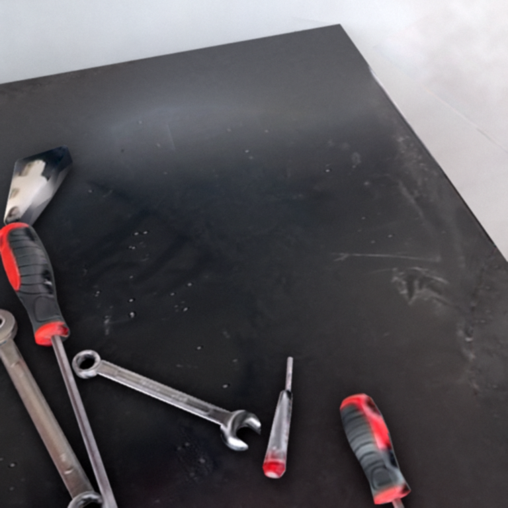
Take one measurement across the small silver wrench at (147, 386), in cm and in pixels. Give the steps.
Real span ≈ 12.9 cm
Edge pixels: (78, 353), (238, 429)
Span in the image = √((238 - 78)² + (429 - 353)²) = 177 px
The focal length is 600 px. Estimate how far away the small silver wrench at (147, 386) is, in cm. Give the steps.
Distance from the camera = focal length × real span / span in the image = 600 × 12.9 / 177 = 43.7 cm
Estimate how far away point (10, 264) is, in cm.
45.5
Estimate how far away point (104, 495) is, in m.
0.366
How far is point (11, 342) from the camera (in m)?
0.444
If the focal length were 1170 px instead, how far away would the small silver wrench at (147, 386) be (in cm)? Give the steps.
Distance from the camera = focal length × real span / span in the image = 1170 × 12.9 / 177 = 85.3 cm
